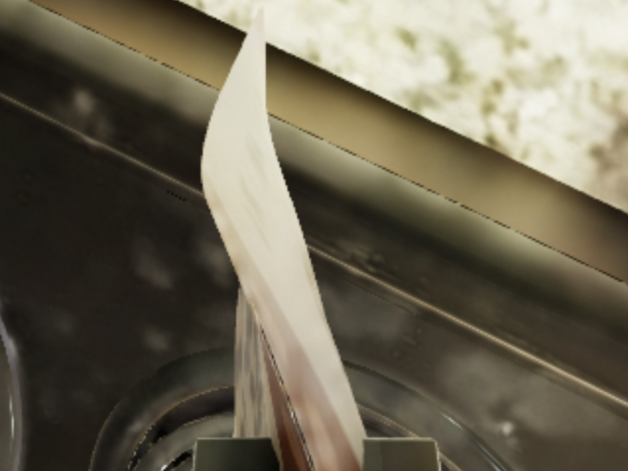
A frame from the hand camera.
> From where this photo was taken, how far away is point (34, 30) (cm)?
Around 46.0 centimetres.
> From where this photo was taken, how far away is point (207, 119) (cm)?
Around 44.3 centimetres.
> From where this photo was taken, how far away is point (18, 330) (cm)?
Around 51.0 centimetres.
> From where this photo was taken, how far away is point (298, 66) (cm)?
Around 49.0 centimetres.
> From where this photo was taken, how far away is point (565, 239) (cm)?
Around 44.3 centimetres.
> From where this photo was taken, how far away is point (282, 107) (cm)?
Around 46.5 centimetres.
